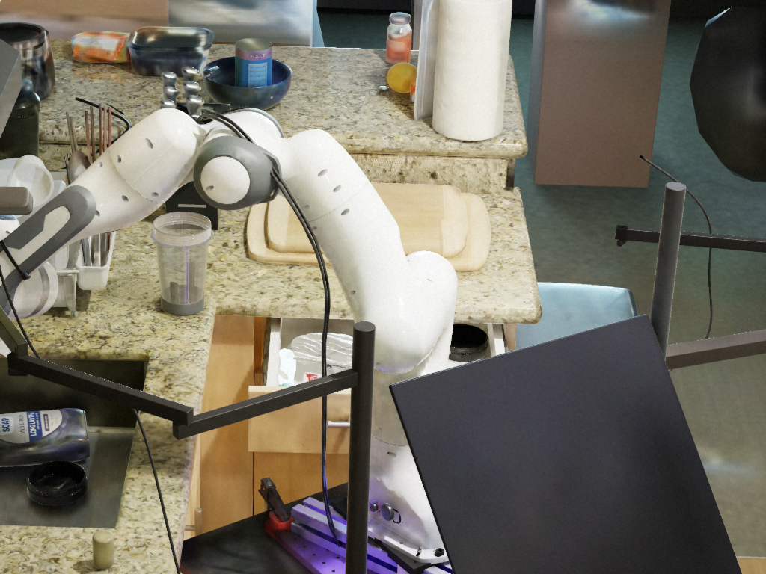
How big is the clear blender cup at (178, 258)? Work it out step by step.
True size ≈ 17.8 cm
Endpoints: (171, 314), (185, 211)
Size in the image = √((185 - 171)² + (314 - 211)²) = 104 px
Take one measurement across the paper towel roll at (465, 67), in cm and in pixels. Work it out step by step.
True size ≈ 17.9 cm
Endpoints: (417, 64), (506, 71)
Size in the image = √((506 - 417)² + (71 - 64)²) = 89 px
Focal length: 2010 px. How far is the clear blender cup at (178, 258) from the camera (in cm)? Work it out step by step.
Distance = focal length · true size / size in the image = 2010 · 17.8 / 104 = 344.0 cm
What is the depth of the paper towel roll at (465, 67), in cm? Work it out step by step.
Distance = focal length · true size / size in the image = 2010 · 17.9 / 89 = 404.3 cm
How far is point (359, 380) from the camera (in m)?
2.504
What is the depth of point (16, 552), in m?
2.792
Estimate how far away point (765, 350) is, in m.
2.965
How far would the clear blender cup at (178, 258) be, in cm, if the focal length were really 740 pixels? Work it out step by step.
Distance = focal length · true size / size in the image = 740 · 17.8 / 104 = 126.7 cm
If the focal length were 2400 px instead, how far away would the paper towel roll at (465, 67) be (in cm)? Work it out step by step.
Distance = focal length · true size / size in the image = 2400 · 17.9 / 89 = 482.7 cm
